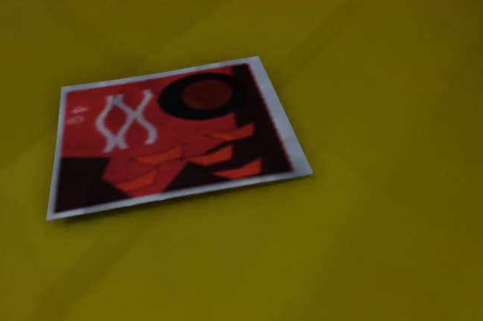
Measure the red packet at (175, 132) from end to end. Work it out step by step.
Physical span ≈ 6.5 cm
Edges: (54, 154), (285, 113)
Apparent span = √((285 − 54)² + (154 − 113)²) = 235 px
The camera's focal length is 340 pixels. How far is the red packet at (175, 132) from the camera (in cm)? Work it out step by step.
Distance from the camera = focal length × physical span / apparent span = 340 × 6.5 / 235 = 9.4 cm
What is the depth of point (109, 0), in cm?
13.7
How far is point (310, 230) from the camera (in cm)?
8.7
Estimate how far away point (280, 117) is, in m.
0.102
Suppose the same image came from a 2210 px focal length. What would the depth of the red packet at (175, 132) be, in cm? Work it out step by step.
Distance from the camera = focal length × physical span / apparent span = 2210 × 6.5 / 235 = 61.1 cm
